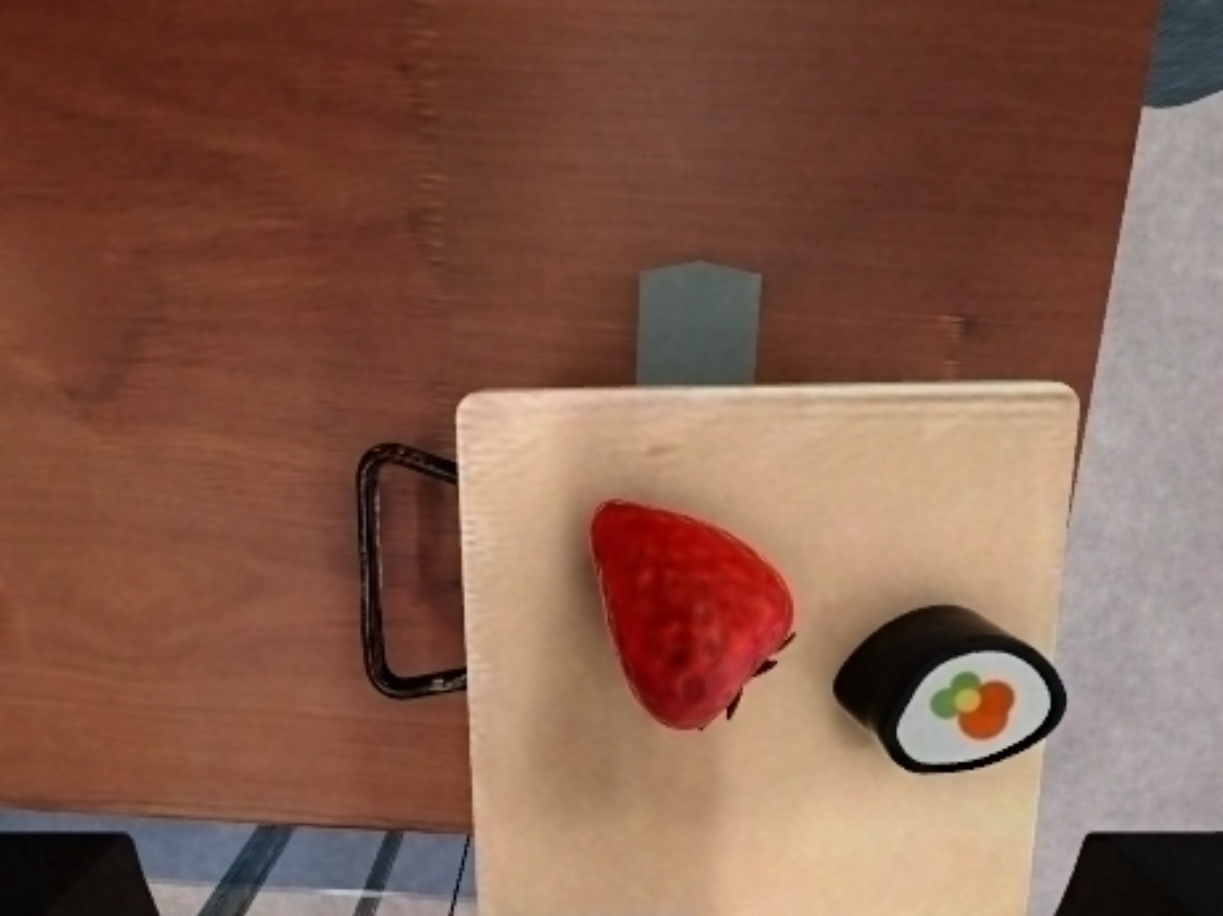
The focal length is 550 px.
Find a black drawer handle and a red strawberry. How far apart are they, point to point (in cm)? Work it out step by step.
Black drawer handle: at (404, 691), depth ≈ 22.0 cm
Red strawberry: at (701, 585), depth ≈ 10.7 cm
Difference across the image ≈ 11.9 cm
Depth difference = 22.0 - 10.7 = 11.3 cm
Total distance = sqrt(difference across the image^2 + depth difference^2) = sqrt(11.9^2 + 11.3^2) = 16.4 cm
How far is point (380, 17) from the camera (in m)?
0.226
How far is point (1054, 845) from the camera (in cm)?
102.3
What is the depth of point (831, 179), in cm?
23.1
